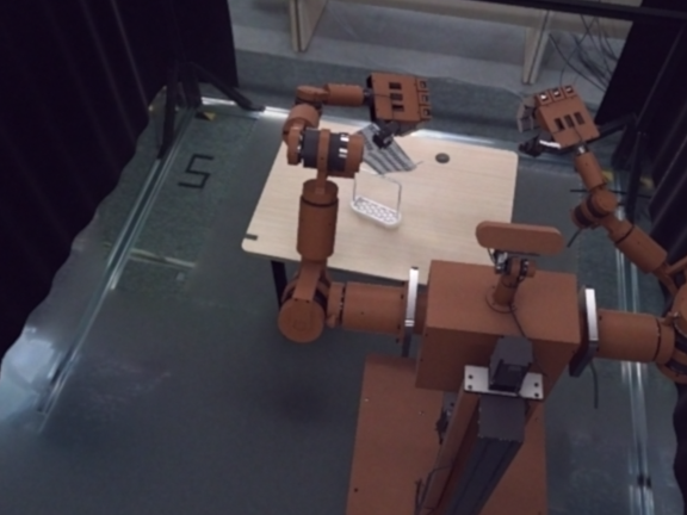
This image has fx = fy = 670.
How far does the camera sit from the small white towel rack located at (394, 218) (metres)? -> Roughly 2.11 meters
please estimate depth for the point at (387, 478)
[metres] -> Roughly 1.99 meters
Please determine how far apart the point at (511, 359) and the small white towel rack located at (394, 218) are. [metres] -> Roughly 1.04 meters
Judging by depth only, is the point at (620, 246) nearer to the viewer than the point at (515, 301)? -> No
Can you tell if the point at (419, 382) is more than 3.5 meters away from the camera? -> No
